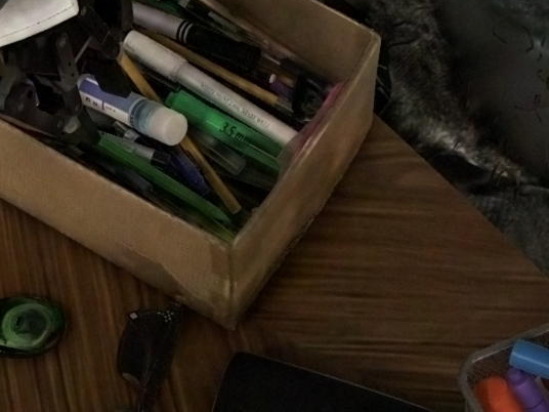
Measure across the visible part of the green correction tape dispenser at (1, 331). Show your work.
True span ≈ 4.1 cm
Edge pixels: (1, 298), (1, 356)
Span in the image = 356 - 298 = 58 px
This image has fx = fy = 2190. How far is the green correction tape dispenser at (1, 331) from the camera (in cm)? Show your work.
Distance = focal length × true span / span in the image = 2190 × 4.1 / 58 = 154.8 cm
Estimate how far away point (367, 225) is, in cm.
152.4
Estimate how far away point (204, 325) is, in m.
1.483
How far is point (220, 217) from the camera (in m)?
1.472
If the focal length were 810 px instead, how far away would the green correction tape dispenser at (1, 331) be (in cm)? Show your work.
Distance = focal length × true span / span in the image = 810 × 4.1 / 58 = 57.3 cm
